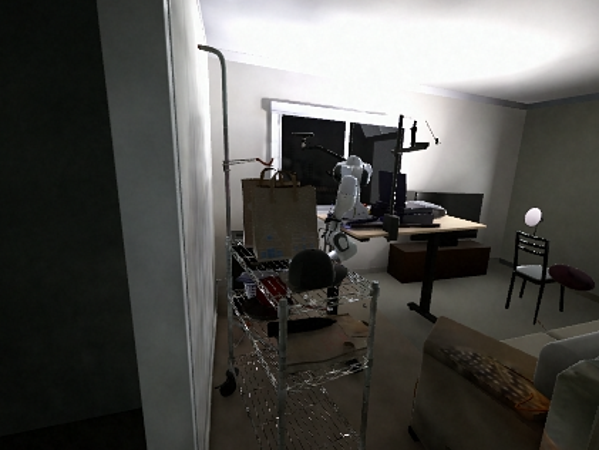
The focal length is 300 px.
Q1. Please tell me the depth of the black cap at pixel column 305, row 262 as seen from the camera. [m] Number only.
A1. 1.08

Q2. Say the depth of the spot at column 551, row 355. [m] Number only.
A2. 1.00

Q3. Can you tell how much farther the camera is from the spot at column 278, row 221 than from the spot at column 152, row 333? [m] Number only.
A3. 0.48

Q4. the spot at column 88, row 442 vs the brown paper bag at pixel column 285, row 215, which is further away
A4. spot at column 88, row 442

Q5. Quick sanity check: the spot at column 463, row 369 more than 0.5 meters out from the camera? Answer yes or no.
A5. yes

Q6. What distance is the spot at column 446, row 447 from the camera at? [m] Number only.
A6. 1.29

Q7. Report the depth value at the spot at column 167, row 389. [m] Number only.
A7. 1.02

